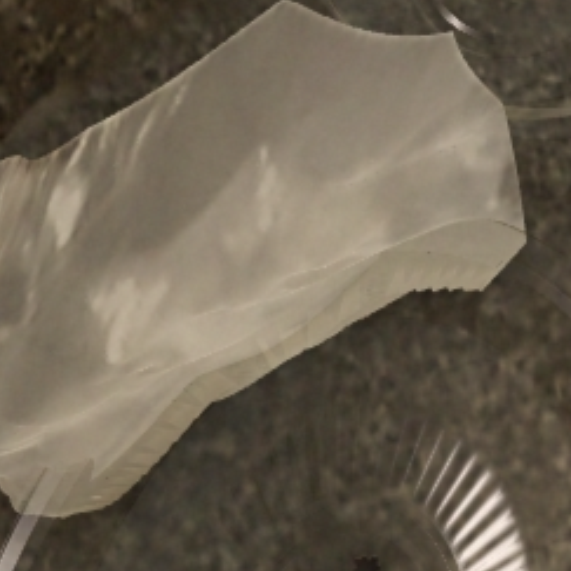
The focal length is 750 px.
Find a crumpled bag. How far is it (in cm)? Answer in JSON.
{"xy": [379, 144], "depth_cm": 15.1}
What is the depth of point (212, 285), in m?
0.152
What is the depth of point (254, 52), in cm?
16.9
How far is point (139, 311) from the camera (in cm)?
14.6
